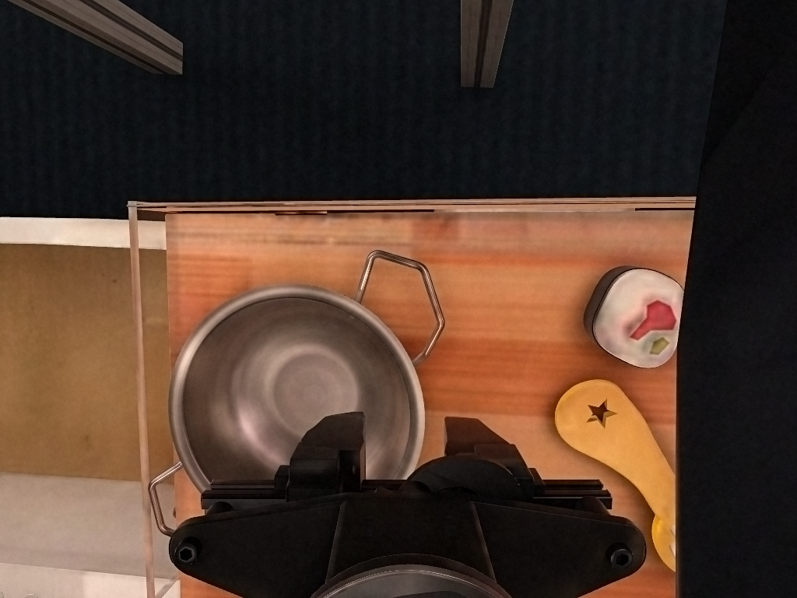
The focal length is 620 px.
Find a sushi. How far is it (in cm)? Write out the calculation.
Location: (651, 306)
Endpoints: (616, 358), (657, 271)
Span in pixels = √((657 - 616)² + (358 - 271)²) = 96 px
True span ≈ 3.3 cm
Distance = focal length · true span / span in pixels = 620 · 3.3 / 96 = 21.3 cm
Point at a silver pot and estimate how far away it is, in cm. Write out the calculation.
Location: (258, 404)
Endpoints: (168, 418), (429, 355)
Span in pixels = √((429 - 168)² + (418 - 355)²) = 268 px
True span ≈ 10.0 cm
Distance = focal length · true span / span in pixels = 620 · 10.0 / 268 = 23.1 cm
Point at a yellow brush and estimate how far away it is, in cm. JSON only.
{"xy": [626, 432], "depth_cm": 22.9}
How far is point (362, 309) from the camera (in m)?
0.21
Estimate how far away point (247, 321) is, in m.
0.24
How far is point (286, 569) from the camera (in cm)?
12.9
